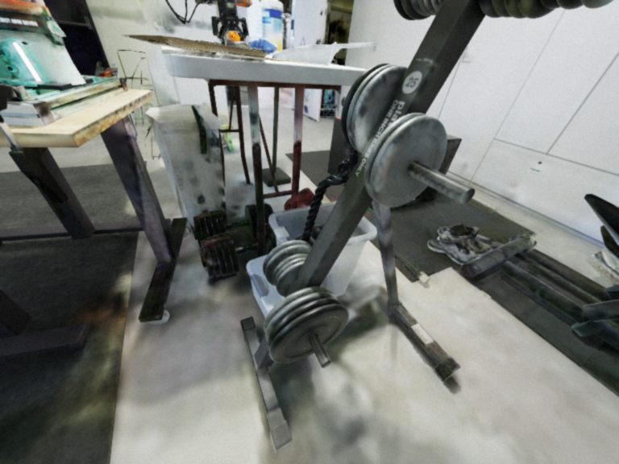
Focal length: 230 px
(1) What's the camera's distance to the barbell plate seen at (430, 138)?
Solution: Approx. 383 millimetres
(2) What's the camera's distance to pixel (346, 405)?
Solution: Approx. 752 millimetres
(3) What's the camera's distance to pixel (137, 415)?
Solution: Approx. 688 millimetres
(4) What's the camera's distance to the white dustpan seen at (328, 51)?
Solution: Approx. 717 millimetres
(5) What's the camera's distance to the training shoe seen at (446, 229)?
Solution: Approx. 1509 millimetres
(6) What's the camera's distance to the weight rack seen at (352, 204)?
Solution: Approx. 475 millimetres
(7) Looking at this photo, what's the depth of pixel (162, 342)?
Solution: Approx. 857 millimetres
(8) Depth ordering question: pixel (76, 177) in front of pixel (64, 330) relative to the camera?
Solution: No
